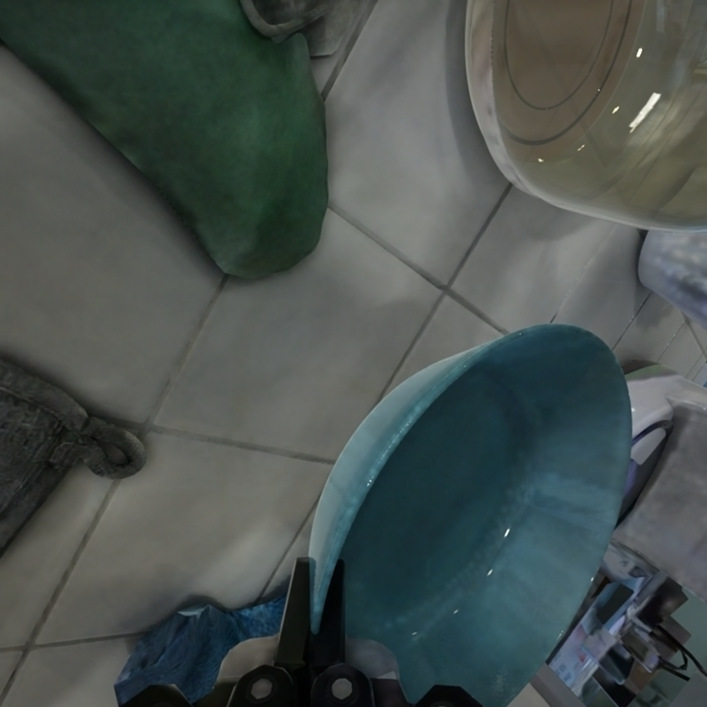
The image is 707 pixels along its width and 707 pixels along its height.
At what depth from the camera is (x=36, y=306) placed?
0.473 ft

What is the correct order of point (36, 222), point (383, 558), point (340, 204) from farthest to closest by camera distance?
1. point (340, 204)
2. point (383, 558)
3. point (36, 222)

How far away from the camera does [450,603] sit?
0.628 feet

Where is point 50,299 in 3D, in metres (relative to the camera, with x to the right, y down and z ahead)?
(-0.094, -0.017, 0.145)

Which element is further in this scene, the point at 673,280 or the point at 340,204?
the point at 673,280

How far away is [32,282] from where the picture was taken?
5.53 inches

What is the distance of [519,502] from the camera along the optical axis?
0.666 ft

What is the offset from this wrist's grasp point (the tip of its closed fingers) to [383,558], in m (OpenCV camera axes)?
(0.020, 0.006, 0.032)

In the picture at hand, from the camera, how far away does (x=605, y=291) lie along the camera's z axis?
0.342 meters

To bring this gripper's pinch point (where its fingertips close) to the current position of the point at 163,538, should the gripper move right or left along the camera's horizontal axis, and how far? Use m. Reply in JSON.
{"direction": "left", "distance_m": 0.077}

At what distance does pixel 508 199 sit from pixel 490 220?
0.57 inches

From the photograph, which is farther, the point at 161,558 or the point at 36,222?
the point at 161,558

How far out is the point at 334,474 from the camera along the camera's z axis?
13.0 cm

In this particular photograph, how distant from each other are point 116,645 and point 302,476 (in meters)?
0.118

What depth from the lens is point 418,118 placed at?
190mm

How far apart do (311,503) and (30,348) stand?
6.40 inches

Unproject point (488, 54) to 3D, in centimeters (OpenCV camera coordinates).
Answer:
(4.6, -10.3, 16.0)

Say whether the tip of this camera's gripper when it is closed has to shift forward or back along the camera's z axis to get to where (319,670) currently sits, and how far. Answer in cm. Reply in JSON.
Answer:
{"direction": "back", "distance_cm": 3.8}

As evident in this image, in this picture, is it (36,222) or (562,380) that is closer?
(36,222)

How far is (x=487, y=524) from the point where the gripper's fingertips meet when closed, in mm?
94

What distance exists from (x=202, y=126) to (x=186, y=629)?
21.4 cm

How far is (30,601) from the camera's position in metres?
0.188

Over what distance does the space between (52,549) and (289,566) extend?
0.430 ft

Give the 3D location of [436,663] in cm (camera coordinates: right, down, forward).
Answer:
(3.1, 11.6, 17.4)

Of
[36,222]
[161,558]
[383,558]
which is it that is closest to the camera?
[36,222]

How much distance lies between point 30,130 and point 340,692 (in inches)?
6.06

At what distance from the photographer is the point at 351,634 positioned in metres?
0.158
